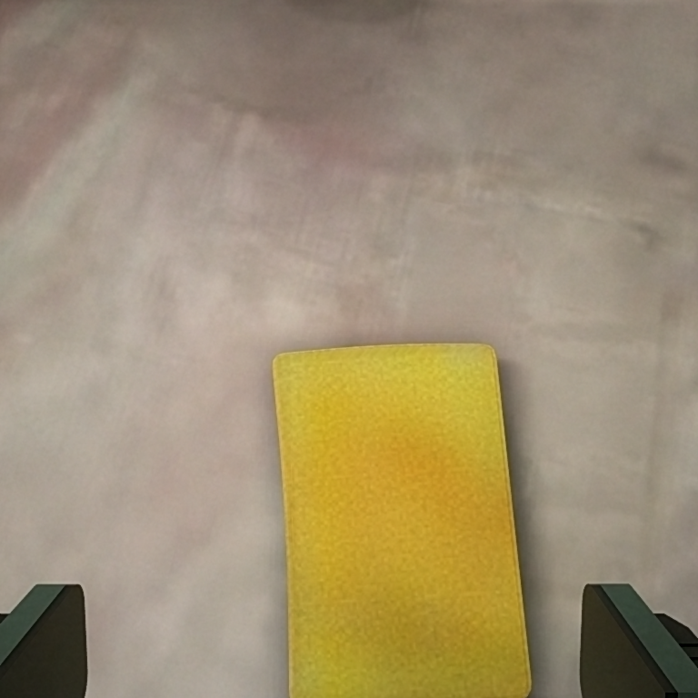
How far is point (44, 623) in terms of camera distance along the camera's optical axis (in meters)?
0.125

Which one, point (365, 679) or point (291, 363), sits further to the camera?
point (291, 363)

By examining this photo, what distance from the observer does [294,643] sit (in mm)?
238

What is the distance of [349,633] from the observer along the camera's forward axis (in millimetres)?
238

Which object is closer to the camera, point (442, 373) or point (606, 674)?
point (606, 674)

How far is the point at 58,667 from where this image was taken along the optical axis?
0.131m

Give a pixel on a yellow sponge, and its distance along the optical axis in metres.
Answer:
(421, 481), 0.251 metres

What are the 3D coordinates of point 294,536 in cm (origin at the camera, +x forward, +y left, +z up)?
(24.7, 1.6, -5.5)

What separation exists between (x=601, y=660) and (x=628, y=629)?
0.013m

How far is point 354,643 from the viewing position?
0.238 m

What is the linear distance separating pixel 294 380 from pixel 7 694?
0.514 ft

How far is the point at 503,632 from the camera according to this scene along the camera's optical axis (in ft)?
0.780

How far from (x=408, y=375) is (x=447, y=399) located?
0.014 meters

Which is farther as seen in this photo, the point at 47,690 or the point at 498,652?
the point at 498,652

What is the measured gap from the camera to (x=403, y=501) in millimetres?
249

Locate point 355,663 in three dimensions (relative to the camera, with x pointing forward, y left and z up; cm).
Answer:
(23.6, -0.2, -8.9)

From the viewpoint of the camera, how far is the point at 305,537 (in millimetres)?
247

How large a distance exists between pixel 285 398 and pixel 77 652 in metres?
0.127
